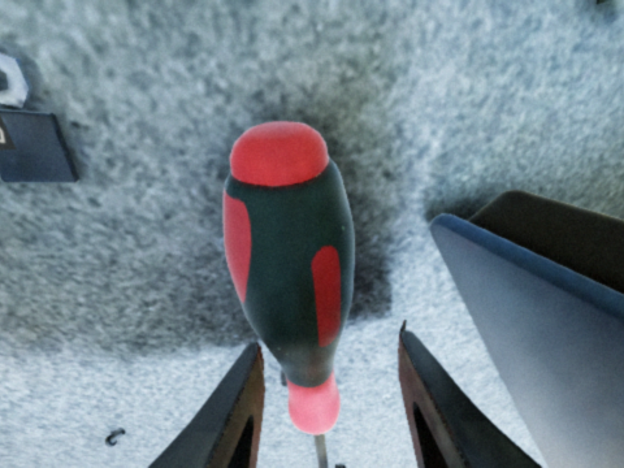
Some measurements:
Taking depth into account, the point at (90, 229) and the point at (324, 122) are 65 millimetres apart.
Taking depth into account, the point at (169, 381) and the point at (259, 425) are 45 millimetres apart.
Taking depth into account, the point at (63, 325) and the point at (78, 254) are 29 millimetres apart.
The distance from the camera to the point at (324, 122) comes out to 73 millimetres.
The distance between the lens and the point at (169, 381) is 117 millimetres.
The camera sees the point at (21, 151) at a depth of 68 millimetres.
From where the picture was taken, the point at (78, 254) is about 85 millimetres away.
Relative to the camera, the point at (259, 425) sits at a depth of 91 millimetres.
